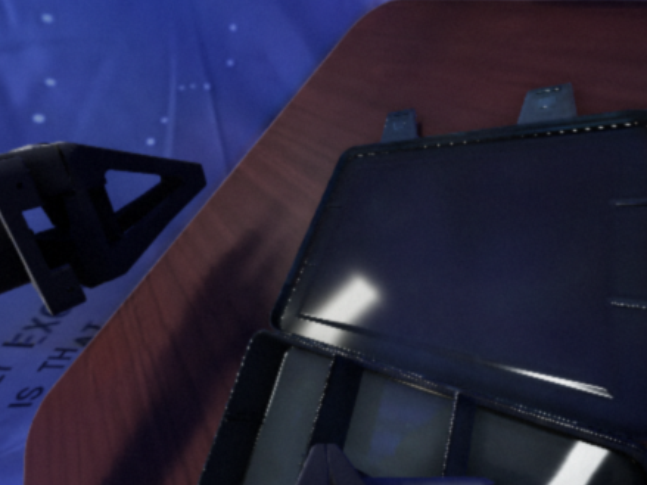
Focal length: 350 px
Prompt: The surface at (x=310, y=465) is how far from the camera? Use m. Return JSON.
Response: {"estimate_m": 0.081}

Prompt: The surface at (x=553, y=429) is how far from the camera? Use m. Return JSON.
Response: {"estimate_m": 0.154}

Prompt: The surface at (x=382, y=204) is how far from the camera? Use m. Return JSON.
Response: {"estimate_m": 0.245}

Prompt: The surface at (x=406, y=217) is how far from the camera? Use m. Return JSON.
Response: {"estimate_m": 0.229}

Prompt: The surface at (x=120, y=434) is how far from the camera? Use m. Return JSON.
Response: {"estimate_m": 0.296}

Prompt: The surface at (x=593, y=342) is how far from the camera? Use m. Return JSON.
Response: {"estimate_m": 0.149}

